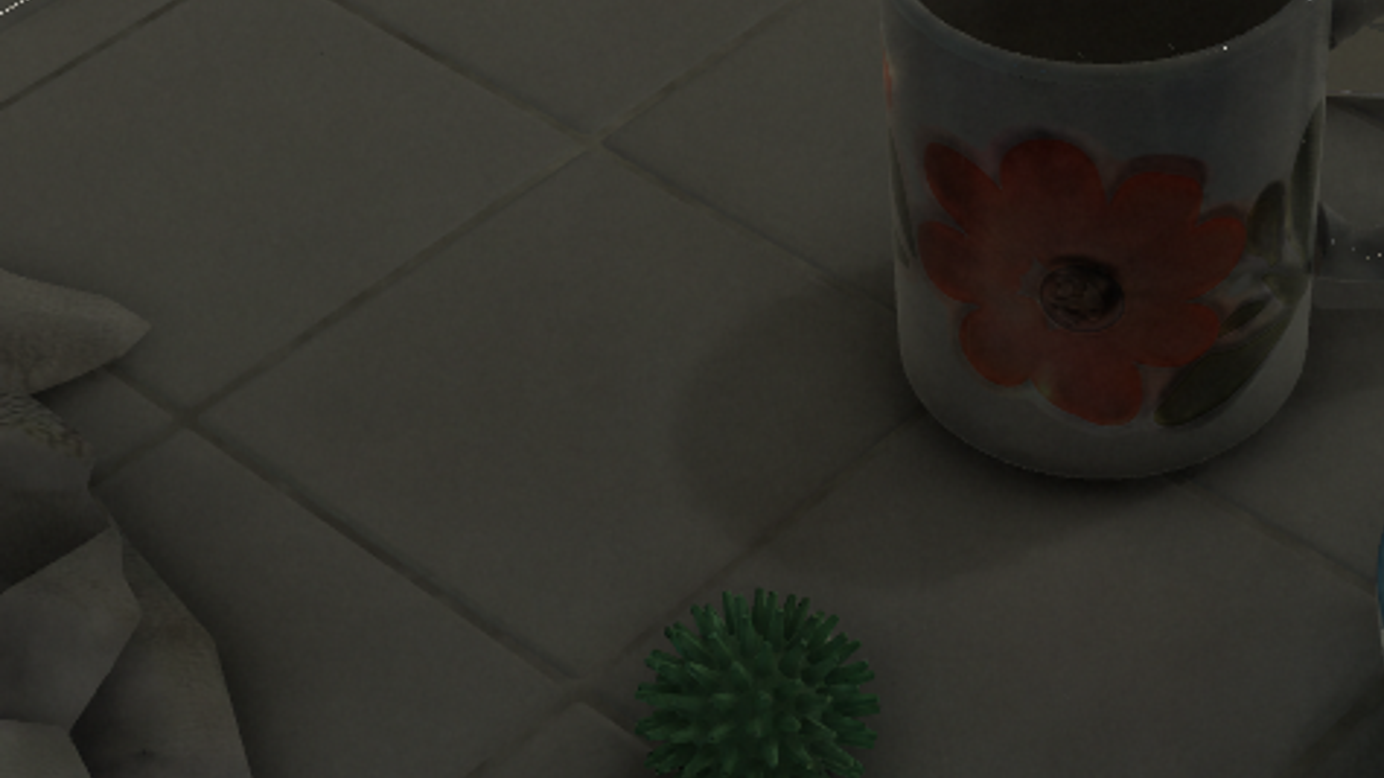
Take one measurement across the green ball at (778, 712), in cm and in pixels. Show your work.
True span ≈ 4.0 cm
Endpoints: (652, 712), (879, 712)
Apparent span = 879 - 652 = 227 px
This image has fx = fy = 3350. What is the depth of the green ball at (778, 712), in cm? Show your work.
Distance from the camera = focal length * true span / apparent span = 3350 * 4.0 / 227 = 59.0 cm
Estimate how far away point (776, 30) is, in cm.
75.0
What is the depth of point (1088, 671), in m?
0.606
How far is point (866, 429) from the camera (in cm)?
65.4
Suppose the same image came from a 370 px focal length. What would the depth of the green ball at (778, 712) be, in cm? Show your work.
Distance from the camera = focal length * true span / apparent span = 370 * 4.0 / 227 = 6.5 cm
